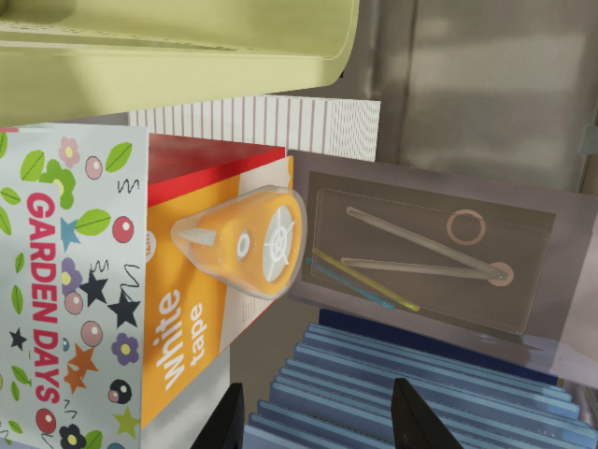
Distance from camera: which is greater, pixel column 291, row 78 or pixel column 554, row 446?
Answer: pixel column 554, row 446
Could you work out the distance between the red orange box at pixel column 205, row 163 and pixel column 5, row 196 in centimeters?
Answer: about 9.8 centimeters
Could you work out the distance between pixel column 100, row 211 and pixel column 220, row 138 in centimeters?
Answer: about 22.4 centimeters
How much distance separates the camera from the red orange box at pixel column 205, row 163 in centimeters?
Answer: about 22.9 centimeters
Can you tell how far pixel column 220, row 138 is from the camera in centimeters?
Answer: about 34.8 centimeters
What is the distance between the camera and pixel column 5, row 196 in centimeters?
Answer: about 14.7 centimeters
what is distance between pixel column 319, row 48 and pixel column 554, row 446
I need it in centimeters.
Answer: about 23.9 centimeters
